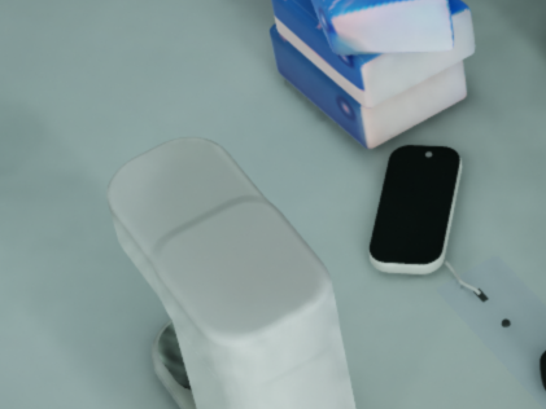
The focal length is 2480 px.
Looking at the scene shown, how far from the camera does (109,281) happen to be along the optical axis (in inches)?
77.45

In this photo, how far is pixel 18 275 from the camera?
1986 millimetres

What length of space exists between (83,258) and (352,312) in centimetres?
23.1

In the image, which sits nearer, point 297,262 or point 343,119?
point 297,262

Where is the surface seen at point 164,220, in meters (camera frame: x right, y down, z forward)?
(-0.076, 0.011, 1.720)

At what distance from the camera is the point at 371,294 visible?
1.918 meters

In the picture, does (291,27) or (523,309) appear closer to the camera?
(523,309)

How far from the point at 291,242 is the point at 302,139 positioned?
36.4 cm

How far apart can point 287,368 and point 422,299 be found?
261 millimetres

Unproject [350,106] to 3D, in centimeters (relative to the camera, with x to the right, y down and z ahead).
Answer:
(6.3, -7.9, 199.4)

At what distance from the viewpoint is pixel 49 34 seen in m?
2.173

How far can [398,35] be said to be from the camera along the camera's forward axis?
1.920 meters

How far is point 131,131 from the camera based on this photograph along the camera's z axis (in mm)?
2077

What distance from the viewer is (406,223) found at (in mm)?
1943

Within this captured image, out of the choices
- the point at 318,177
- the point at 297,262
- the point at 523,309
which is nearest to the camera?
the point at 297,262

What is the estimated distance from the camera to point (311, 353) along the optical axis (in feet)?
5.496

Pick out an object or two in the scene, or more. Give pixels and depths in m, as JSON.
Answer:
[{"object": "white tabletop appliance", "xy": [193, 240], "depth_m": 1.701}, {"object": "black rounded slab", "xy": [420, 194], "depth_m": 1.961}]

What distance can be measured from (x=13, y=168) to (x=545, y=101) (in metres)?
0.445
